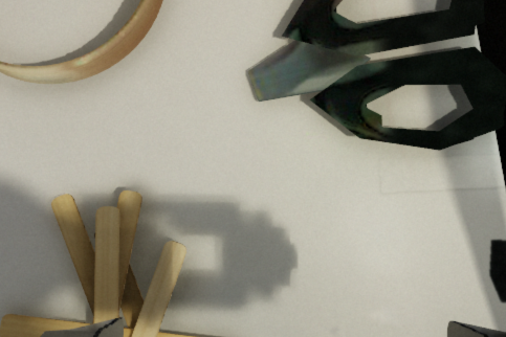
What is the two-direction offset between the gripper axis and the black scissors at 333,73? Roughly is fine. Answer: right by 2 cm, up by 7 cm
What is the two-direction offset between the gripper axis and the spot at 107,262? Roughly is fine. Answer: left by 6 cm, up by 0 cm
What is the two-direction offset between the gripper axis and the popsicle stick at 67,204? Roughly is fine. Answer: left by 8 cm, up by 2 cm
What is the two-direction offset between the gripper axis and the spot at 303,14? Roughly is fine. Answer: right by 1 cm, up by 9 cm
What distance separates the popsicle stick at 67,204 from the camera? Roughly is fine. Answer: about 32 cm
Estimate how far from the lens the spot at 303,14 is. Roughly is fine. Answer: about 33 cm
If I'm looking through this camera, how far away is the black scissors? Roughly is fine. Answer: about 33 cm
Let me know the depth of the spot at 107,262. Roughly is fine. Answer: about 31 cm
